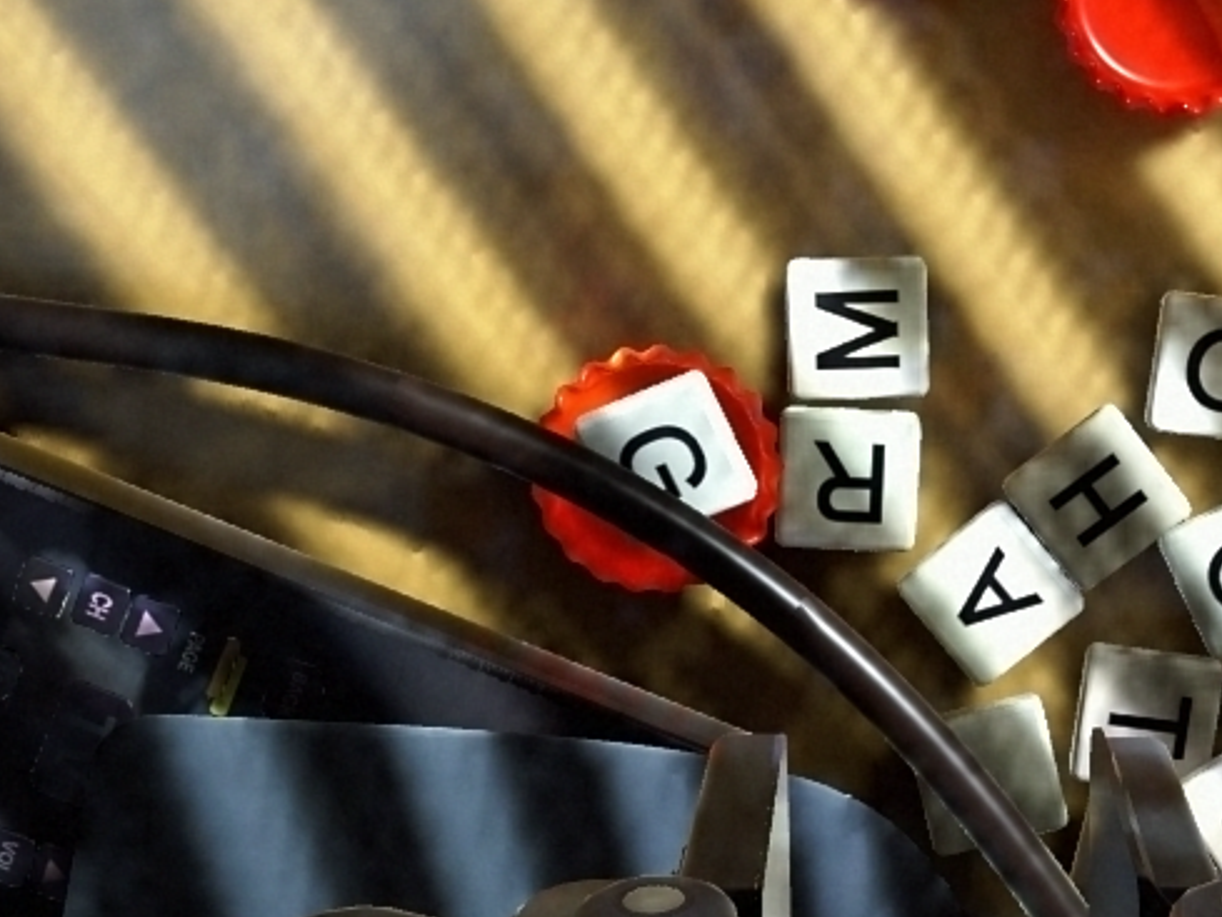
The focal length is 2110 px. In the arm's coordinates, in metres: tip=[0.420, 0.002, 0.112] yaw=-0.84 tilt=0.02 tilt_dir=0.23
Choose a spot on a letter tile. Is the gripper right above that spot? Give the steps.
Letter tile: pixel (978, 603)
Going straight down, the gripper lands at: (917, 591)
Gap right in the picture ≈ 0.008 m
Gap up in the picture ≈ -0.002 m
Picture right, in the arm's axes = (cos(yaw), sin(yaw)) = (cos(-0.84), sin(-0.84)) = (0.667, -0.745)
Picture up, in the arm's axes = (-sin(yaw), cos(yaw)) = (0.745, 0.667)
Move = gap right × picture right + gap up × picture up = 0.008 × (0.667, -0.745) + (-0.002) × (0.745, 0.667) = (0.004, -0.007) m
New position = tip + move = (0.420, 0.002) + (0.004, -0.007) = (0.424, -0.005) m
Distance to move = √(0.004² + (-0.007)²) = 0.008 m
Lined up (within 0.02 m)? 0.008 < 0.02, so yes
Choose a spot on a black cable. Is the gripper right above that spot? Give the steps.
Black cable: pixel (973, 785)
Going straight down, the gripper lands at: (917, 591)
Gap right in the picture ≈ 0.007 m
Gap up in the picture ≈ -0.024 m
Picture right, in the arm's axes = (cos(yaw), sin(yaw)) = (cos(-0.84), sin(-0.84)) = (0.667, -0.745)
Picture up, in the arm's axes = (-sin(yaw), cos(yaw)) = (0.745, 0.667)
Move = gap right × picture right + gap up × picture up = 0.007 × (0.667, -0.745) + (-0.024) × (0.745, 0.667) = (-0.013, -0.021) m
New position = tip + move = (0.420, 0.002) + (-0.013, -0.021) = (0.407, -0.019) m
Distance to move = √((-0.013)² + (-0.021)²) = 0.025 m
Lined up (within 0.02 m)? 0.025 ≥ 0.02, so no
